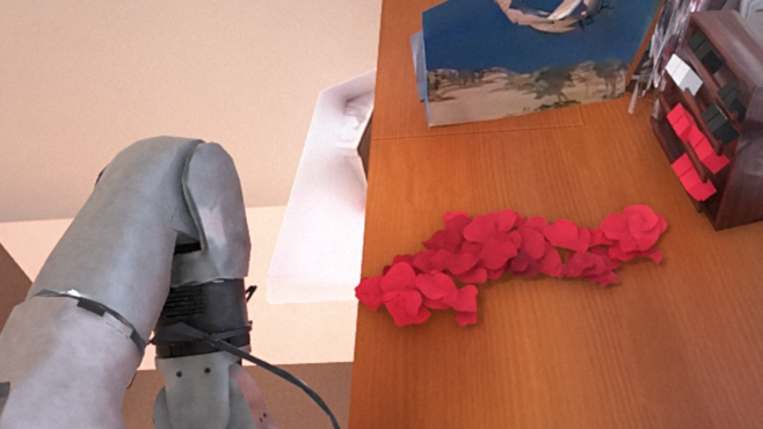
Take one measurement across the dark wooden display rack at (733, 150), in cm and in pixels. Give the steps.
Actual span ≈ 21.3 cm
Edge pixels: (703, 210), (760, 32)
Span in the image = √((760 − 703)² + (210 − 32)²) = 187 px
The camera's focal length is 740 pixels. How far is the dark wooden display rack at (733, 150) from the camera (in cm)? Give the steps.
Depth = focal length × actual span ÷ span in the image = 740 × 21.3 ÷ 187 = 84.3 cm
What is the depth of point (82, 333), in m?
0.35
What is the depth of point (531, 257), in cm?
83.1
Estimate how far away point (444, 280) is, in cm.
80.6
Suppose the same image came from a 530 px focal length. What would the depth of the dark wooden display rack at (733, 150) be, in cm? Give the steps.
Depth = focal length × actual span ÷ span in the image = 530 × 21.3 ÷ 187 = 60.4 cm
